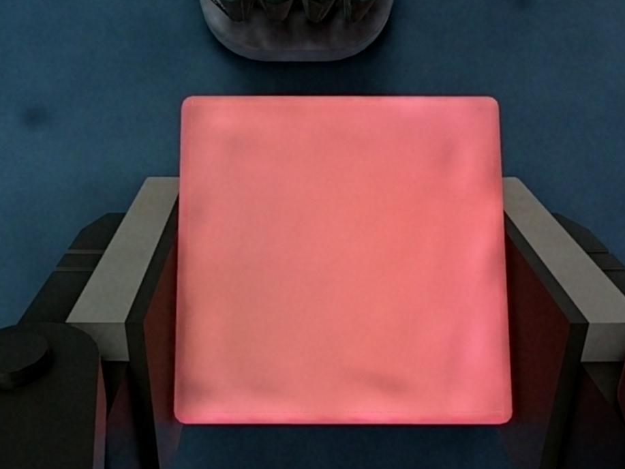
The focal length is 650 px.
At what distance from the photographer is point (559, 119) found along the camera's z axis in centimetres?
13.0

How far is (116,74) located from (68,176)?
0.023 metres

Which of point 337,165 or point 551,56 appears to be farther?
point 551,56

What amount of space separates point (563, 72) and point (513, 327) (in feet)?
0.263

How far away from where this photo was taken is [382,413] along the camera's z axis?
69 mm

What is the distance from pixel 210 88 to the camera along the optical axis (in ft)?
0.422

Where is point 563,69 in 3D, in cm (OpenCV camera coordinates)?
(5.0, -3.3, 13.1)

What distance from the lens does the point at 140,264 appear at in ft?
0.209

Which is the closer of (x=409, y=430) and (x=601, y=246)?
(x=601, y=246)

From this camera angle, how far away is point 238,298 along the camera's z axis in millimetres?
69

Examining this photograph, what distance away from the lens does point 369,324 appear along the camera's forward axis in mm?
69

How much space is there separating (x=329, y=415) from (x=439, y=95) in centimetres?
8.1

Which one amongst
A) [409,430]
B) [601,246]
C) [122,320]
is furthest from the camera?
[409,430]

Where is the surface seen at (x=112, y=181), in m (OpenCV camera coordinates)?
(-0.040, -0.010, 0.127)

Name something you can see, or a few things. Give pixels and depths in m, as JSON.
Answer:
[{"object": "pink cube", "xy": [385, 201], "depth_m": 0.071}]

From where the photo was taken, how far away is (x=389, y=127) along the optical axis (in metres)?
0.072

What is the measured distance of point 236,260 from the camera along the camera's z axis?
0.229 ft

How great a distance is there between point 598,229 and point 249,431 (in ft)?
0.257
